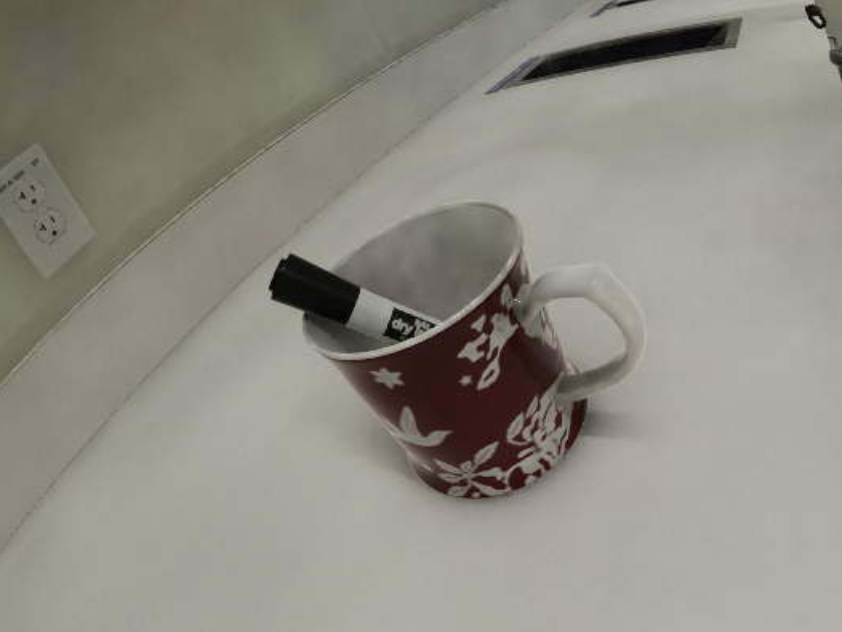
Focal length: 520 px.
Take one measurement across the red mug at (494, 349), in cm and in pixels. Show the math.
True size ≈ 12.6 cm
Endpoints: (391, 224), (572, 443)
Apparent size = √((572 - 391)² + (443 - 224)²) = 284 px
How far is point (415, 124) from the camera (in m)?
0.757
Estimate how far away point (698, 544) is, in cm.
15.0
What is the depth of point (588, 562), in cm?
16.3
